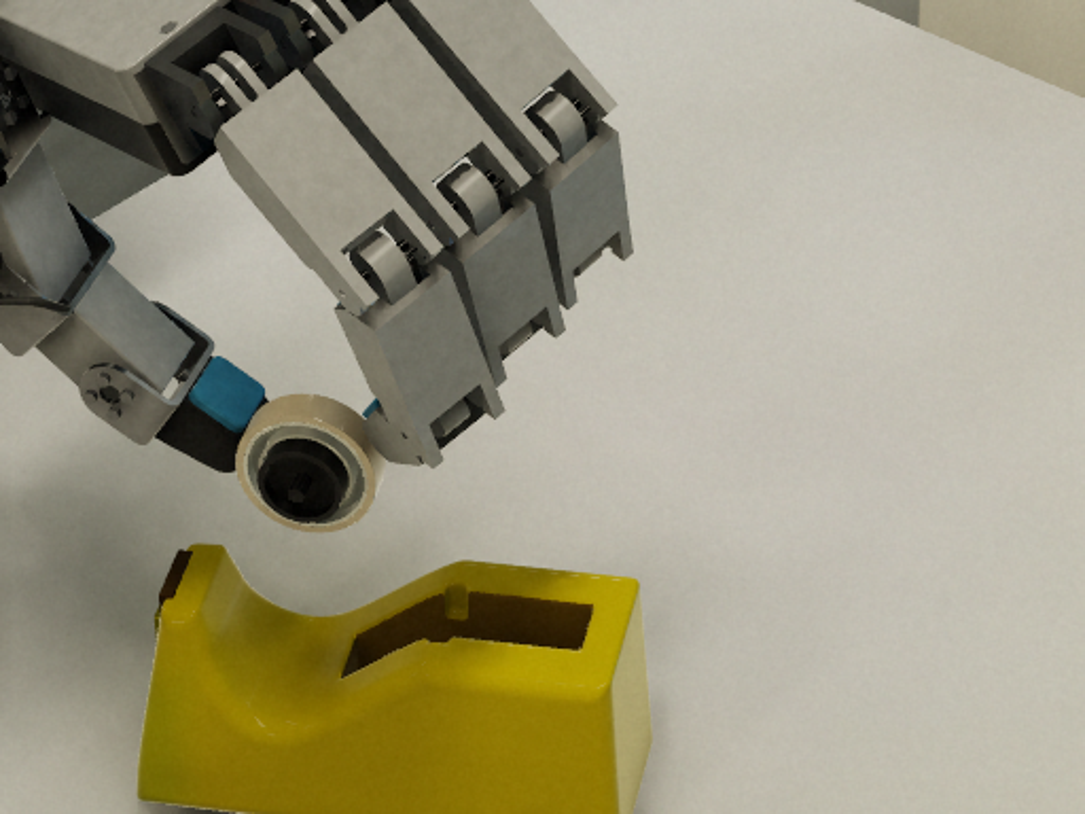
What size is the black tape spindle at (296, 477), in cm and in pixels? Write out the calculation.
True span ~ 2.5 cm
Edges: (262, 460), (342, 500)
Span in pixels = sqrt((342 - 262)**2 + (500 - 460)**2) = 89 px
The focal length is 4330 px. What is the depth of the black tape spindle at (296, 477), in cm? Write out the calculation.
Distance = focal length * true span / span in pixels = 4330 * 2.5 / 89 = 121.6 cm
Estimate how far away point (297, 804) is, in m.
1.295
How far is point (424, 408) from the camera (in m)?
1.159
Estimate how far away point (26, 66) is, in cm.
120.2
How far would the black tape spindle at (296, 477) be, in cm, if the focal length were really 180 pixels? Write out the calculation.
Distance = focal length * true span / span in pixels = 180 * 2.5 / 89 = 5.1 cm
